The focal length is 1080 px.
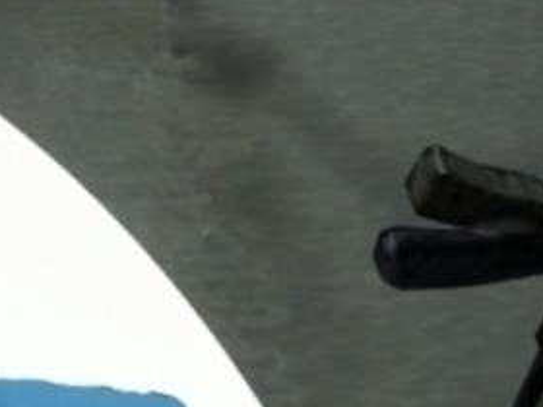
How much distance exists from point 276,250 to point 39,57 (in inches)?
19.22

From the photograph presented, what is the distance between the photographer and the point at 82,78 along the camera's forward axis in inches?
61.41

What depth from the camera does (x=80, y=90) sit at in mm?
1542

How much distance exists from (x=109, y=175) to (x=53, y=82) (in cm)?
20.4

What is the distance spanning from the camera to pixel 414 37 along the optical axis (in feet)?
5.588

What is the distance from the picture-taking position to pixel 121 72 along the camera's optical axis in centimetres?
157.8

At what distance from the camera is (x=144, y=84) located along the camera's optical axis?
156.5 cm

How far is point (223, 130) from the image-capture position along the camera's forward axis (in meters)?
1.515

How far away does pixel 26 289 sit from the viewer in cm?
36.1

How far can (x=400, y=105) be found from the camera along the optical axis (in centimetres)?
159.1

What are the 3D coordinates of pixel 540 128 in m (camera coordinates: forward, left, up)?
(1.587, -0.373, 0.102)

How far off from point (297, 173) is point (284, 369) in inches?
12.73

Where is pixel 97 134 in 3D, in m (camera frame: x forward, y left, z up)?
(1.483, 0.238, 0.095)

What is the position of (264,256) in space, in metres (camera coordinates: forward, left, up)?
(1.363, 0.009, -0.067)

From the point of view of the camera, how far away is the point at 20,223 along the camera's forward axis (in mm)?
381
